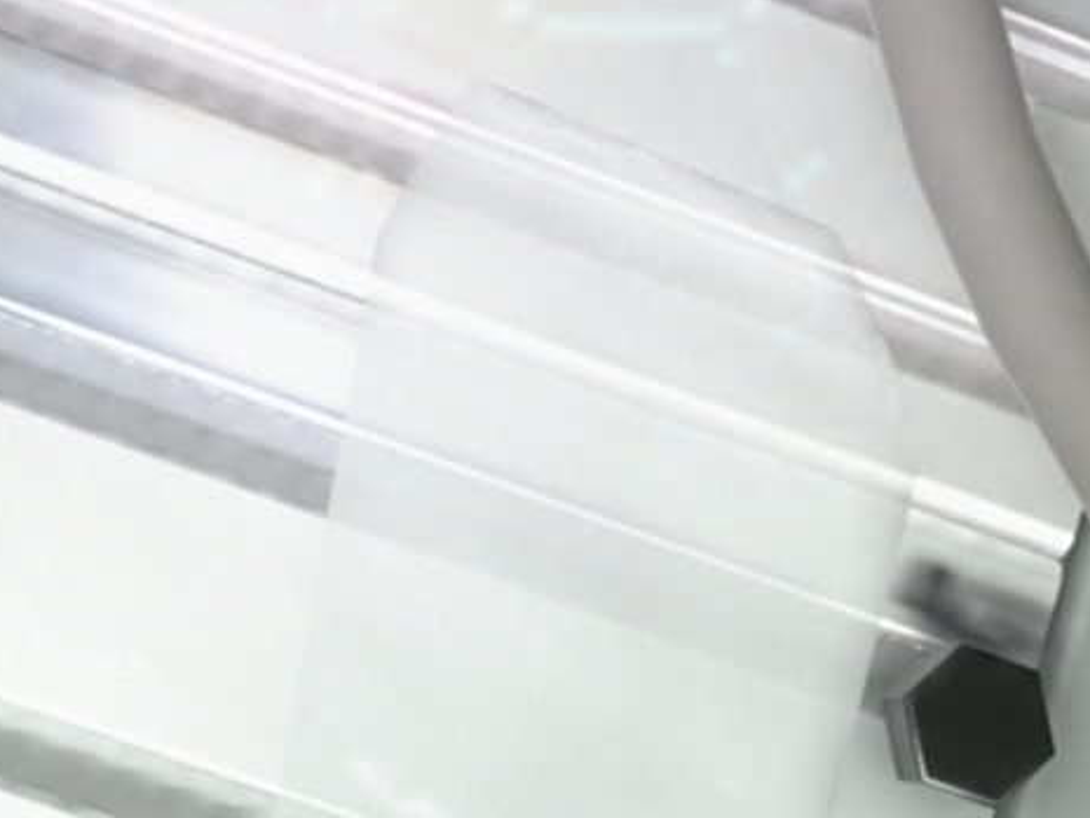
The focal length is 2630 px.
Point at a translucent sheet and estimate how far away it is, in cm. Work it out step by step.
Position in the image: (605, 362)
Opposite edges: (340, 441), (902, 541)
Size in the image = √((902 − 340)² + (541 − 441)²) = 571 px
True size ≈ 6.8 cm
Depth = focal length × true size ÷ size in the image = 2630 × 6.8 ÷ 571 = 31.3 cm
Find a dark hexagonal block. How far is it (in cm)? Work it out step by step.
Position in the image: (964, 741)
Opposite edges: (884, 694), (1054, 757)
Size in the image = √((1054 − 884)² + (757 − 694)²) = 181 px
True size ≈ 2.1 cm
Depth = focal length × true size ÷ size in the image = 2630 × 2.1 ÷ 181 = 30.5 cm
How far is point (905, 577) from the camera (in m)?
0.324
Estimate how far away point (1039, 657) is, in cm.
32.9
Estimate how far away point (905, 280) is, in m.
0.330
